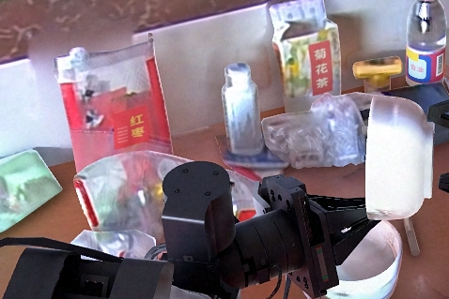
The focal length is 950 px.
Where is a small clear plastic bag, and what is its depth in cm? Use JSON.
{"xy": [311, 140], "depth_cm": 125.3}
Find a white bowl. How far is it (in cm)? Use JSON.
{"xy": [396, 163], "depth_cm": 81.3}
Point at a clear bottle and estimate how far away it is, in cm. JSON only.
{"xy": [418, 62], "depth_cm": 135.0}
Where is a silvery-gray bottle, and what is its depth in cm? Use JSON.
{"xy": [248, 127], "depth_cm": 126.3}
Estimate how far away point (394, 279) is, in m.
1.023
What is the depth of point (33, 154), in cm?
128.4
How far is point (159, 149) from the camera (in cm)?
122.9
